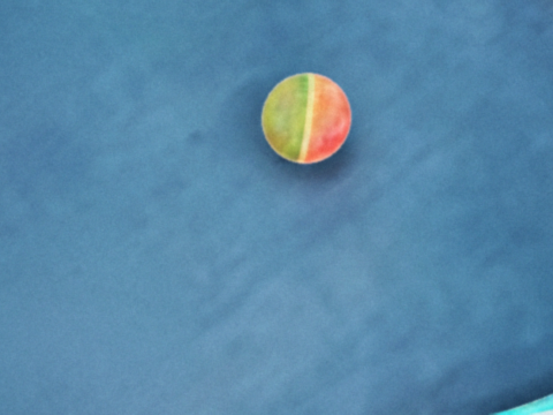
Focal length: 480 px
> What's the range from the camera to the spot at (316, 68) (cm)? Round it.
The spot at (316, 68) sits about 29 centimeters away.
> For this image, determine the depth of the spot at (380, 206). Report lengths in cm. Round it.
The spot at (380, 206) sits about 28 centimeters away.
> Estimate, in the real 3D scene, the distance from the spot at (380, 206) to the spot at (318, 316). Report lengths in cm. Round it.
Around 7 centimeters, point to point.
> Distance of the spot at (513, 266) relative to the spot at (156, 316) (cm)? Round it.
It comes to 20 centimeters.
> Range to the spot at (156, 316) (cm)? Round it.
I'd estimate 26 centimeters.
